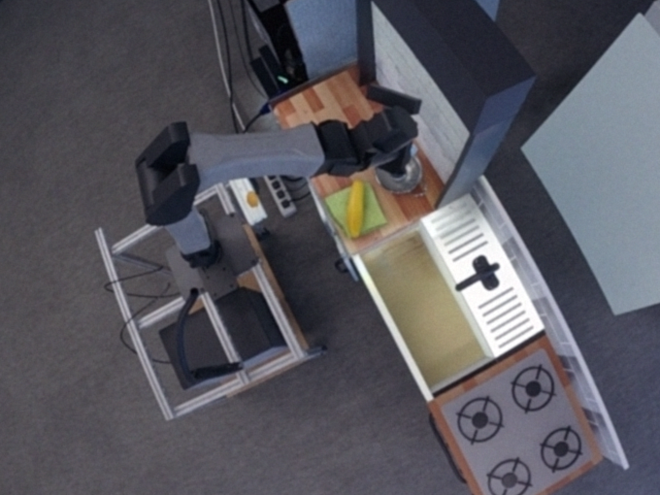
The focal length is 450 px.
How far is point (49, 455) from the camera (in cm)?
145.2
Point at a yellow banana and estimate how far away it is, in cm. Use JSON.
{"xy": [355, 194], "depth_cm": 89.3}
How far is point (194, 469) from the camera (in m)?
1.38
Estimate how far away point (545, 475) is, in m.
0.77
